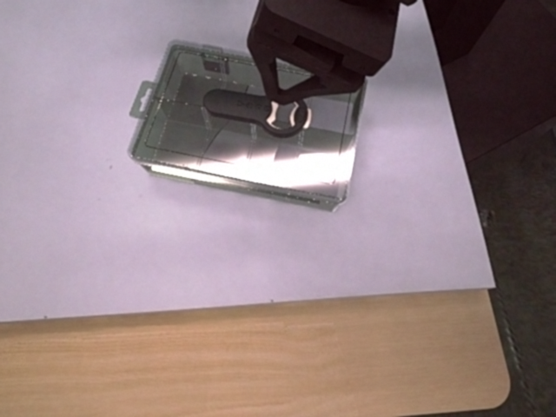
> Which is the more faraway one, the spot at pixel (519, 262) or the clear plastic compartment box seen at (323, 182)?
The spot at pixel (519, 262).
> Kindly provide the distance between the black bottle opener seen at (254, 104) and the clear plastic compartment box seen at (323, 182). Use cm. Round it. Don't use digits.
Nine centimetres.
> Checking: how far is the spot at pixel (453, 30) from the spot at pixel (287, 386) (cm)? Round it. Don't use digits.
Eighty-one centimetres.
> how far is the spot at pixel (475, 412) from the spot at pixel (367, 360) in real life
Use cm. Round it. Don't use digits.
Seventy-four centimetres.
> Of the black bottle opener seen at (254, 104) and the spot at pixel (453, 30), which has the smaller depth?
The black bottle opener seen at (254, 104).
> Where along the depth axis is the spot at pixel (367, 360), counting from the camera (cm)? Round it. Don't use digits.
Thirty-four centimetres.
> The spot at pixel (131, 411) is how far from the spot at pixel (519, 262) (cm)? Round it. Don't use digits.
One hundred one centimetres.
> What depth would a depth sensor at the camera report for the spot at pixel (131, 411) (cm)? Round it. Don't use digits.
Thirty-two centimetres.
